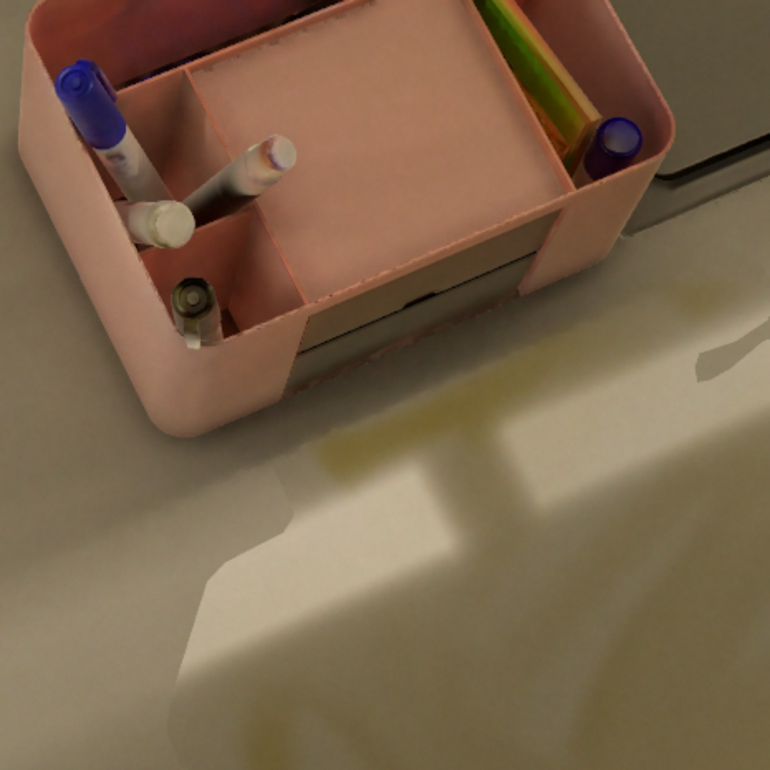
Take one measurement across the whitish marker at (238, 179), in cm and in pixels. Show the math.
Actual span: about 1.5 cm
Endpoints: (228, 165), (254, 200)
Span in the image = sqrt((254 - 228)^2 + (200 - 165)^2) = 44 px
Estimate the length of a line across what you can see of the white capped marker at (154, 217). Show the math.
Actual span: about 1.5 cm
Endpoints: (154, 202), (154, 246)
Span in the image = 246 - 202 = 44 px
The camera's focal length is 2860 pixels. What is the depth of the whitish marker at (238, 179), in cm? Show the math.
Distance = focal length * actual span / span in the image = 2860 * 1.5 / 44 = 97.5 cm
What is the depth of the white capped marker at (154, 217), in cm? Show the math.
Distance = focal length * actual span / span in the image = 2860 * 1.5 / 44 = 97.5 cm
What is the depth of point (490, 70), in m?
1.00
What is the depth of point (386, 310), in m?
1.01
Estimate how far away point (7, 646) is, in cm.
101.6
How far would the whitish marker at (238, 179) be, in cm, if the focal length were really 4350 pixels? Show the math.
Distance = focal length * actual span / span in the image = 4350 * 1.5 / 44 = 148.3 cm
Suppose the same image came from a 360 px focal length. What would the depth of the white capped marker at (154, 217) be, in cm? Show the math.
Distance = focal length * actual span / span in the image = 360 * 1.5 / 44 = 12.3 cm
